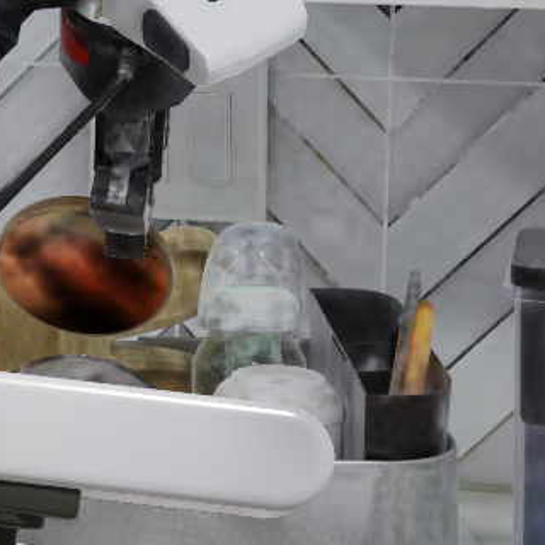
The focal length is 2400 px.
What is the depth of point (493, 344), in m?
1.718
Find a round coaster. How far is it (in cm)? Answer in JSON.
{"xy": [62, 286], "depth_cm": 129.2}
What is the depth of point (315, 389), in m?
1.393
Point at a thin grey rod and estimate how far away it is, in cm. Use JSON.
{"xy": [416, 290], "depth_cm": 145.5}
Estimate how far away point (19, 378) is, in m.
0.646
